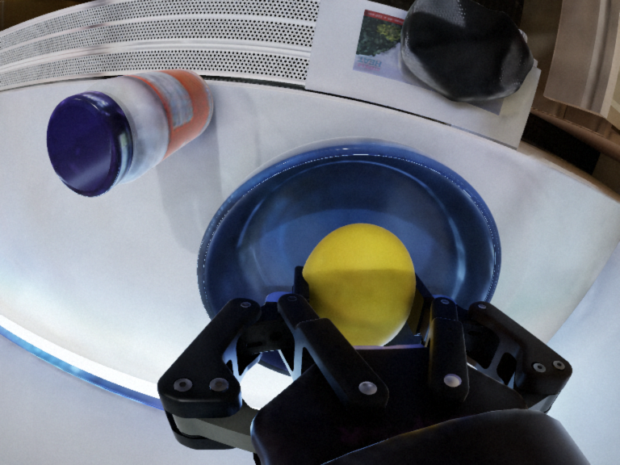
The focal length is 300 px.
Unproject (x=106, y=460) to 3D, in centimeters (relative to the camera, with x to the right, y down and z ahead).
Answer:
(-26.7, 29.8, 24.0)

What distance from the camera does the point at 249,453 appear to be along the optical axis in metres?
0.31

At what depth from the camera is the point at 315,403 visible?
0.229 feet

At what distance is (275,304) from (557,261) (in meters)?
0.29

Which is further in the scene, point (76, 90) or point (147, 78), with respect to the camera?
point (76, 90)

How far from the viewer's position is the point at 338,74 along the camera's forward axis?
12.15 inches

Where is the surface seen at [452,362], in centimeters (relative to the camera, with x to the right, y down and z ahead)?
(4.3, 3.9, 7.7)

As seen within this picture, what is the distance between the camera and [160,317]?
29.0 cm

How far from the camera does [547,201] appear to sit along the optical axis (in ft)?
0.65

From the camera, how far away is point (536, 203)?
20.0 centimetres

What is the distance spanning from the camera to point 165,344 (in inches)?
12.47

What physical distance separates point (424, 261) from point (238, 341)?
158 millimetres

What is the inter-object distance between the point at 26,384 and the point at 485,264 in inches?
24.09

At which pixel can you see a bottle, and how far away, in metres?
(183, 102), 0.132 metres

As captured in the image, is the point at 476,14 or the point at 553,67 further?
the point at 553,67

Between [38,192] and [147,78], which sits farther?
[38,192]

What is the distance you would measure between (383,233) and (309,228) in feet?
0.26

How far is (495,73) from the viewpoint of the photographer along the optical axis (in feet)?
0.85
